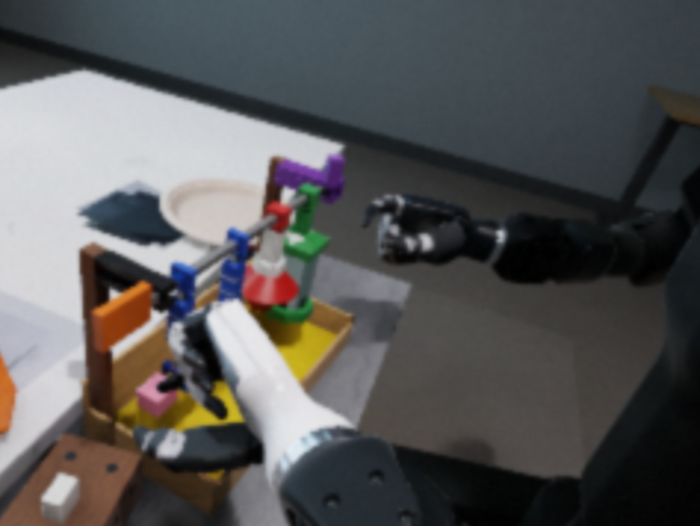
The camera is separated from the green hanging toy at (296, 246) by 61.1 cm.
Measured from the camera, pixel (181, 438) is 33.7 cm away.
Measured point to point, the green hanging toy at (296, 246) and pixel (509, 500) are 46.0 cm apart.
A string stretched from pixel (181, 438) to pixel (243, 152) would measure 83.7 cm.
